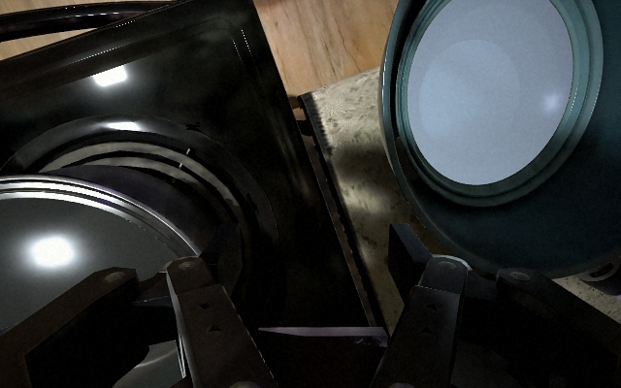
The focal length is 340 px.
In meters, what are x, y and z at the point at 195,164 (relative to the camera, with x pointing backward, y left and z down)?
(-0.270, 0.091, -0.023)

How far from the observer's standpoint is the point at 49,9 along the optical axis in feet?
0.972

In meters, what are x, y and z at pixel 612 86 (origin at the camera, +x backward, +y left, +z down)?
(-0.334, -0.295, -0.105)

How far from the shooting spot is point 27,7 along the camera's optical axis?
0.982 meters

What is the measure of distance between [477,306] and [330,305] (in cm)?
25.1

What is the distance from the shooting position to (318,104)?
33.9cm

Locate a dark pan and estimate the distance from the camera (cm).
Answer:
(196, 231), 22.3 cm

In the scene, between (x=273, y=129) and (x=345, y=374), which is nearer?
(x=345, y=374)

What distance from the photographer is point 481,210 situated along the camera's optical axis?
1.131 ft

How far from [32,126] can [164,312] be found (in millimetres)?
245

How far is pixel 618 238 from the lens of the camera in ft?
0.956

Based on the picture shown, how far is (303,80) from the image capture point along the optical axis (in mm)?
1162

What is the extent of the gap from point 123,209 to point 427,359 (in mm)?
171

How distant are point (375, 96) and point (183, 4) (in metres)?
0.190

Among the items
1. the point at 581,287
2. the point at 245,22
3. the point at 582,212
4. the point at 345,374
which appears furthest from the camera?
the point at 581,287

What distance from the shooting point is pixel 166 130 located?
26.8 centimetres

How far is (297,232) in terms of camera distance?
31.2 cm

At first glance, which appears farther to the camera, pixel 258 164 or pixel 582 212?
pixel 582 212
